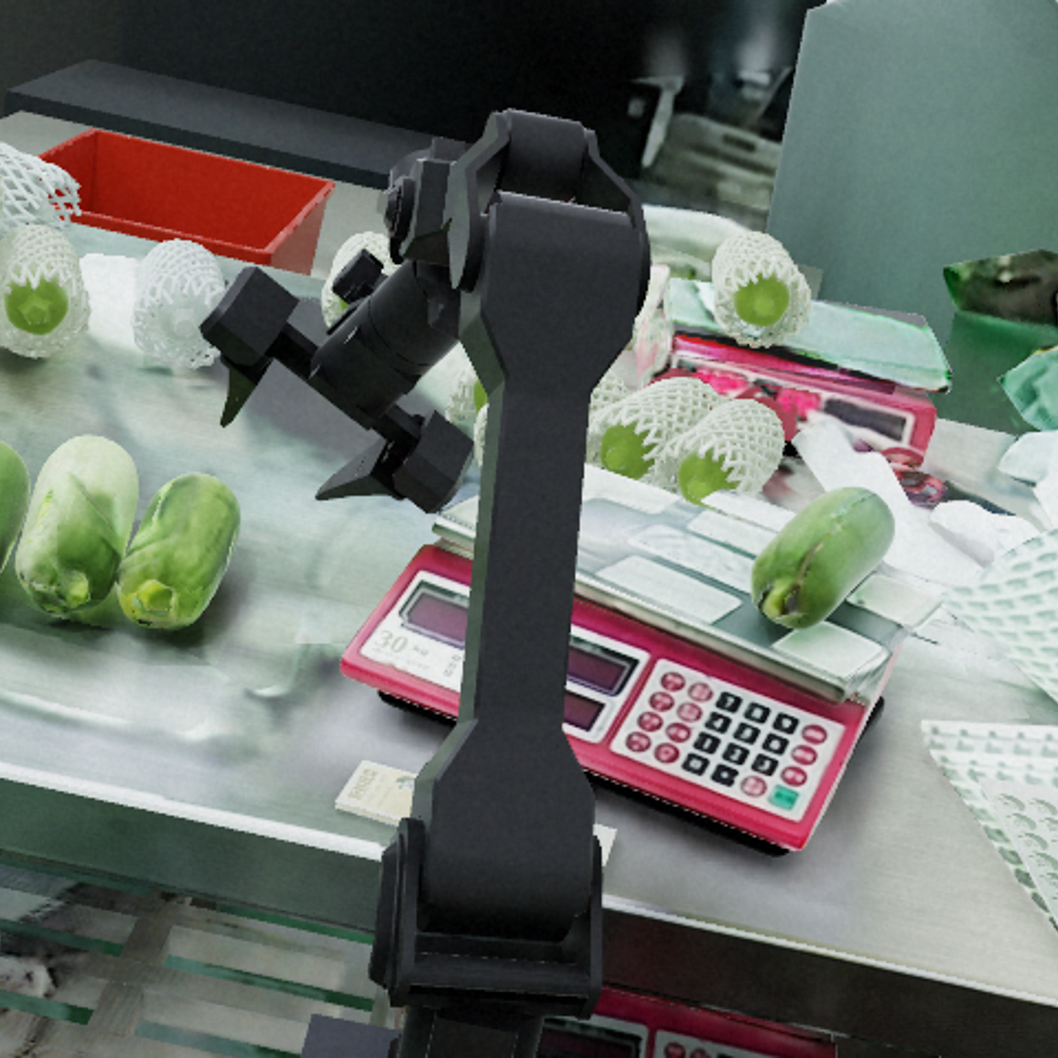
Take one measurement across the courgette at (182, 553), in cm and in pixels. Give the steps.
Actual size ≈ 6.3 cm
Edge pixels: (136, 531), (224, 573)
Size in the image = √((224 − 136)² + (573 − 531)²) = 98 px
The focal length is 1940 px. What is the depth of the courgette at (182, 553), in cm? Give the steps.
Depth = focal length × actual size ÷ size in the image = 1940 × 6.3 ÷ 98 = 124.7 cm
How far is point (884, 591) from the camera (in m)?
1.298
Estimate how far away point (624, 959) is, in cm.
105.8
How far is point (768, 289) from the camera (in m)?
1.856
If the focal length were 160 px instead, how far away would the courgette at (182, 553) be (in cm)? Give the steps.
Depth = focal length × actual size ÷ size in the image = 160 × 6.3 ÷ 98 = 10.3 cm
